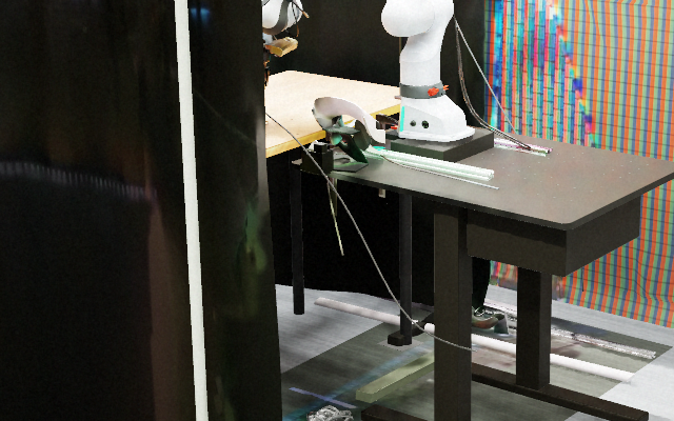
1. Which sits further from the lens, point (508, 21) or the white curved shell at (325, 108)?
point (508, 21)
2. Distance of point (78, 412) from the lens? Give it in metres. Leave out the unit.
4.5
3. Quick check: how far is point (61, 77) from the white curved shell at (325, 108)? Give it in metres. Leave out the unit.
0.7
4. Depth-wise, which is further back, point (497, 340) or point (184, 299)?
point (497, 340)
